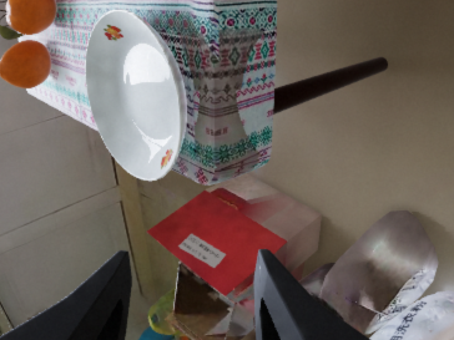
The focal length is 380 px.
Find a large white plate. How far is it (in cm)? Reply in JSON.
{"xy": [121, 94], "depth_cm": 43.1}
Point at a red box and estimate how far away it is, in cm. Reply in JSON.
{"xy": [277, 222], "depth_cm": 92.8}
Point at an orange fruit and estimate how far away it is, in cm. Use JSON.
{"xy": [36, 61], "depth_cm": 54.5}
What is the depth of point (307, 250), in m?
0.959
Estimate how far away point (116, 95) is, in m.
0.434
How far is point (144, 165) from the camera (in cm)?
40.4
